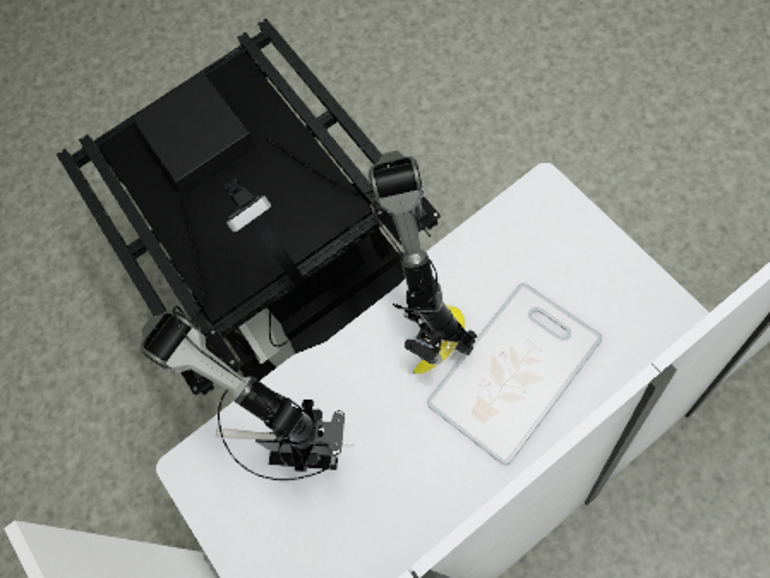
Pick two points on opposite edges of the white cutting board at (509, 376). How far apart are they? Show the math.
Actual size ≈ 36.7 cm
Edge pixels: (466, 435), (562, 307)
Apparent size = √((562 − 466)² + (435 − 307)²) = 160 px
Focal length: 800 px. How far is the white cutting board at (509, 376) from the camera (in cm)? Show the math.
Distance from the camera = focal length × actual size / apparent size = 800 × 36.7 / 160 = 183.5 cm
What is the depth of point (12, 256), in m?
3.00
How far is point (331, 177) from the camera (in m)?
2.08
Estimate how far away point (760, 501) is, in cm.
230.4
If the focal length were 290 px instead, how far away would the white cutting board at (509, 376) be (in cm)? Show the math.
Distance from the camera = focal length × actual size / apparent size = 290 × 36.7 / 160 = 66.5 cm
